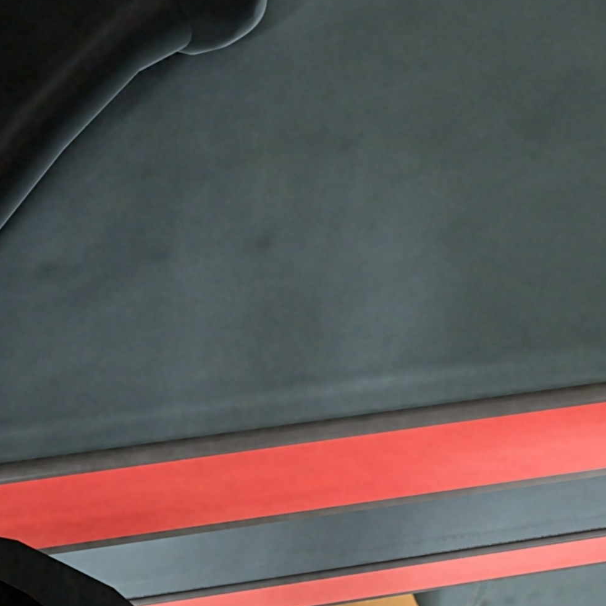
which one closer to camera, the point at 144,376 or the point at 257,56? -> The point at 144,376, by the look of it.
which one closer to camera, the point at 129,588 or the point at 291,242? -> The point at 291,242, by the look of it.
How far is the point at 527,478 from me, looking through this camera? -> The camera is 8.3 inches from the point at 527,478.
